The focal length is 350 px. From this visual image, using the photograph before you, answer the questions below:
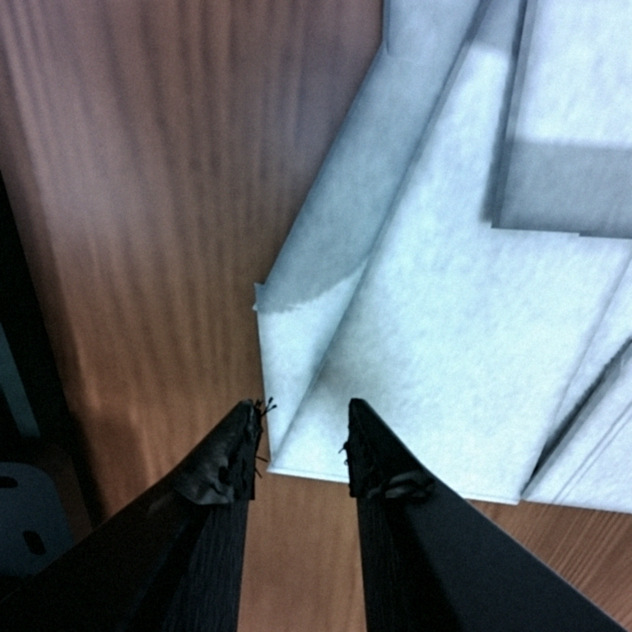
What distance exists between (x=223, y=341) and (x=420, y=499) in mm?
93

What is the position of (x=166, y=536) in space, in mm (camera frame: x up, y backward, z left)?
(-28, -44, 19)

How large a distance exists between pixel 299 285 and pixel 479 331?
6.4 centimetres

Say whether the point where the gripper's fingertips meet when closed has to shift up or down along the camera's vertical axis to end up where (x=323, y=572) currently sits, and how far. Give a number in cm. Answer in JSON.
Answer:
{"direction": "down", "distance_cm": 12.1}

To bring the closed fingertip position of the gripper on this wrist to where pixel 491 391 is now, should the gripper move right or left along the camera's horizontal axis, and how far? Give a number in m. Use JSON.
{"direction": "right", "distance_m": 0.070}

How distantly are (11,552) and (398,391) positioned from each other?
164mm

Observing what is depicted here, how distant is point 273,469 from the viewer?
0.148 m

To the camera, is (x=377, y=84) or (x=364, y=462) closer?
(x=364, y=462)

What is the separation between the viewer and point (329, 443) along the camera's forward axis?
0.461ft

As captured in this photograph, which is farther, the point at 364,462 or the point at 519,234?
the point at 519,234

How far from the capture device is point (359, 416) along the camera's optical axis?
0.257 feet

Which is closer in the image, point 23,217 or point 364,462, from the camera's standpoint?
point 364,462

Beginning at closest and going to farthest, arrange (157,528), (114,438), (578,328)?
(157,528) < (578,328) < (114,438)

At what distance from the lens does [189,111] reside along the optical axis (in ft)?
0.309

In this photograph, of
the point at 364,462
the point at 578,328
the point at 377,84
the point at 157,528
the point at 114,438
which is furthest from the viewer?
the point at 114,438

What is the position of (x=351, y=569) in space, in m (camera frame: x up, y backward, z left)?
(-0.146, -0.200, -0.021)

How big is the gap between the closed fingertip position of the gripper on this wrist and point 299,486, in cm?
8.9

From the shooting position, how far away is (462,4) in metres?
0.082

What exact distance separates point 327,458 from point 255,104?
0.425 feet

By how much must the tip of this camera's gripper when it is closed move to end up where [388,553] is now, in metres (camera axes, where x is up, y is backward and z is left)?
(-0.006, 0.045, -0.014)

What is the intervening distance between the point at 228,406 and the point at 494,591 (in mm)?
119

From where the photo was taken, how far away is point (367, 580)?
68 millimetres

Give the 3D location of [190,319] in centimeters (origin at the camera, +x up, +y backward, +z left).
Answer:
(-0.1, -12.3, 4.5)

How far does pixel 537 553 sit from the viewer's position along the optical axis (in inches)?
7.88

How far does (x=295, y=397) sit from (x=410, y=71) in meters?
0.109

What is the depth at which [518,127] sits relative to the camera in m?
0.085

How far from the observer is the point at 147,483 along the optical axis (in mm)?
160
